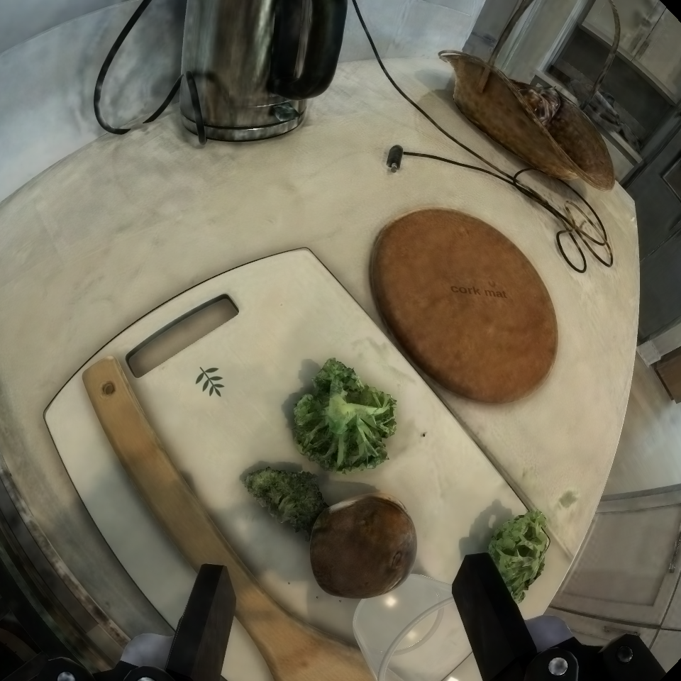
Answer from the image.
<question>Lining up with the wooden spatula at [330, 654] — what's the left/right and up/down move for the gripper in centimeters? Answer in a sentence.</question>
<answer>The sideways and vertical offset from the gripper's axis to the wooden spatula at [330, 654] is 0.3 cm left and 10.4 cm down.</answer>
<question>Lining up with the brown round trivet at [463, 344] — what's the left/right and up/down move for the gripper in centimeters? Answer in a sentence.</question>
<answer>The sideways and vertical offset from the gripper's axis to the brown round trivet at [463, 344] is 9.3 cm right and 3.7 cm up.</answer>
<question>Lining up with the green leafy vegetable at [334, 434] — what's the left/right and up/down move for the gripper in centimeters? Answer in a sentence.</question>
<answer>The sideways and vertical offset from the gripper's axis to the green leafy vegetable at [334, 434] is 0.2 cm left and 1.0 cm up.</answer>
<question>Lining up with the spot at pixel [112, 99] — what's the left/right and up/down move for the gripper in centimeters? Answer in a sentence.</question>
<answer>The sideways and vertical offset from the gripper's axis to the spot at pixel [112, 99] is 23.9 cm left and 29.5 cm up.</answer>
<question>Lining up with the spot at pixel [52, 157] — what's the left/right and up/down move for the gripper in centimeters? Answer in a sentence.</question>
<answer>The sideways and vertical offset from the gripper's axis to the spot at pixel [52, 157] is 30.3 cm left and 23.3 cm up.</answer>
<question>is the small broccoli floret at [272, 484] left of the jaws</question>
<answer>yes</answer>
